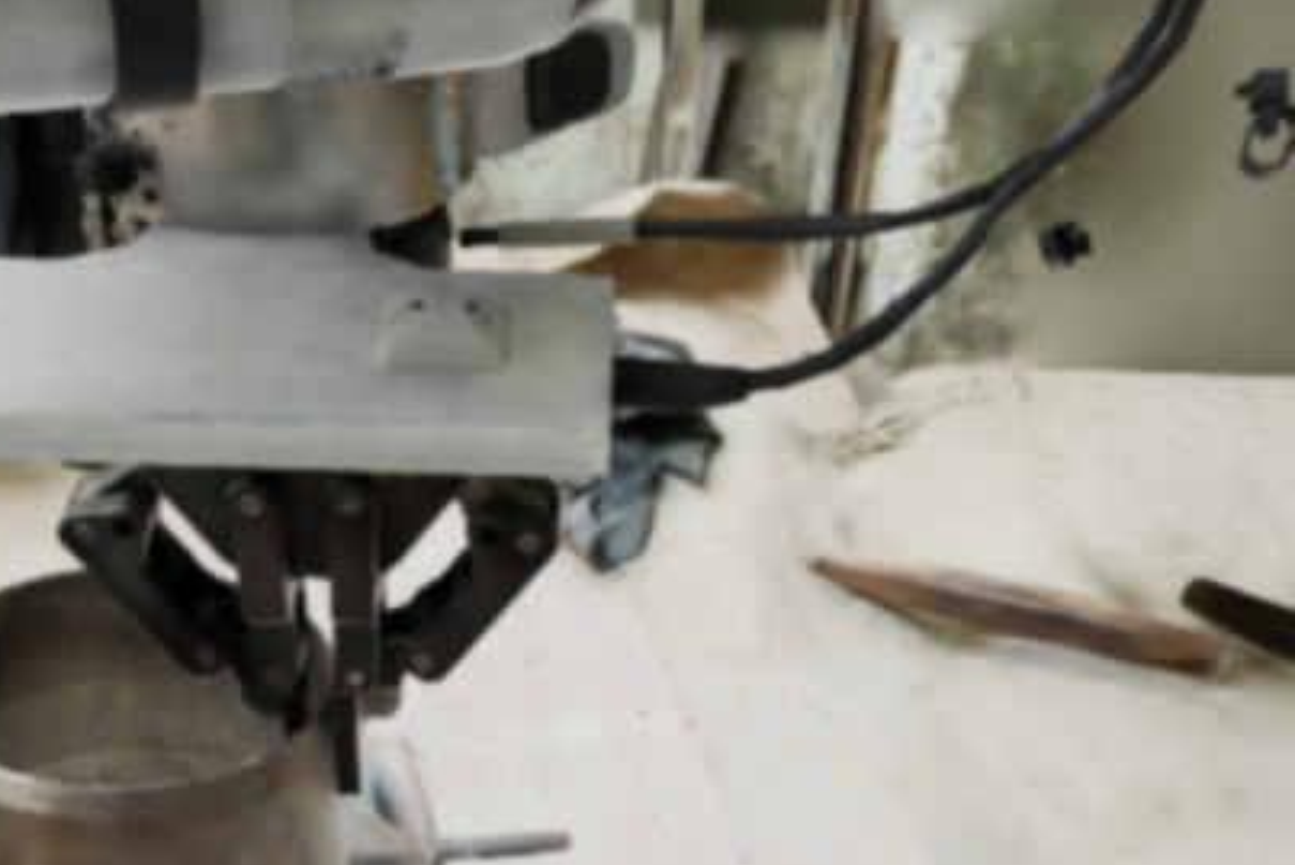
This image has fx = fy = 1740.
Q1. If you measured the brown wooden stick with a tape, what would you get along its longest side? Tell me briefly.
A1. About 0.3 metres.

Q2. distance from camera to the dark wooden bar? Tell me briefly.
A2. Looks like 1.2 metres.

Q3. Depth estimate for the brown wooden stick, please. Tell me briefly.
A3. The depth is 1.2 metres.

